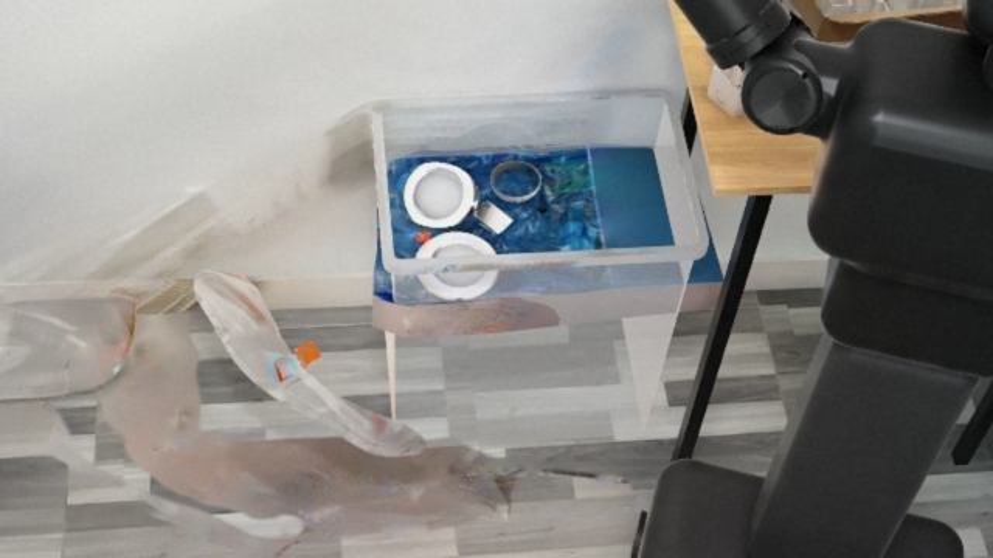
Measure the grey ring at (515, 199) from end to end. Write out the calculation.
True span ~ 8.2 cm
Edge pixels: (490, 182), (541, 182)
Span in pixels = 541 - 490 = 51 px
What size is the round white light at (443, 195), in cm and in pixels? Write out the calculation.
True span ~ 13.1 cm
Edge pixels: (396, 195), (479, 195)
Span in pixels = 479 - 396 = 83 px
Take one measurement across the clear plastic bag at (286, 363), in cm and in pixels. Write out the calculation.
True span ~ 42.8 cm
Edge pixels: (193, 280), (390, 457)
Span in pixels = sqrt((390 - 193)**2 + (457 - 280)**2) = 265 px
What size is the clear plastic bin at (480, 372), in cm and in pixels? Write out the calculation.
True span ~ 45.9 cm
Edge pixels: (391, 274), (704, 255)
Span in pixels = sqrt((704 - 391)**2 + (274 - 255)**2) = 314 px
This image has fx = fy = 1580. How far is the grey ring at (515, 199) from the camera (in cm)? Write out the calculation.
Depth = focal length * true span / span in pixels = 1580 * 8.2 / 51 = 254.0 cm
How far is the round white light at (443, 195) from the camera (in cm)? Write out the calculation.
Depth = focal length * true span / span in pixels = 1580 * 13.1 / 83 = 249.4 cm
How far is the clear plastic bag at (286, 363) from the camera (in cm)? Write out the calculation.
Depth = focal length * true span / span in pixels = 1580 * 42.8 / 265 = 255.2 cm
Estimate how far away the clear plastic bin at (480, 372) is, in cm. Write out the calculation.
Depth = focal length * true span / span in pixels = 1580 * 45.9 / 314 = 231.0 cm
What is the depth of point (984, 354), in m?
1.798
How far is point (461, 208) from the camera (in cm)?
247.1
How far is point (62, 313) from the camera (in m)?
2.738
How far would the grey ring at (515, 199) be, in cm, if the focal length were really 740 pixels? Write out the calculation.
Depth = focal length * true span / span in pixels = 740 * 8.2 / 51 = 119.0 cm
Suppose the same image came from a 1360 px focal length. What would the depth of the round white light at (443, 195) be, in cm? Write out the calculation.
Depth = focal length * true span / span in pixels = 1360 * 13.1 / 83 = 214.7 cm
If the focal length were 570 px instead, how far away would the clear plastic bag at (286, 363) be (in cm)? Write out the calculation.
Depth = focal length * true span / span in pixels = 570 * 42.8 / 265 = 92.1 cm
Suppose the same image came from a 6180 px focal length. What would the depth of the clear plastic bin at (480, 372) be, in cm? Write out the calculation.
Depth = focal length * true span / span in pixels = 6180 * 45.9 / 314 = 903.4 cm
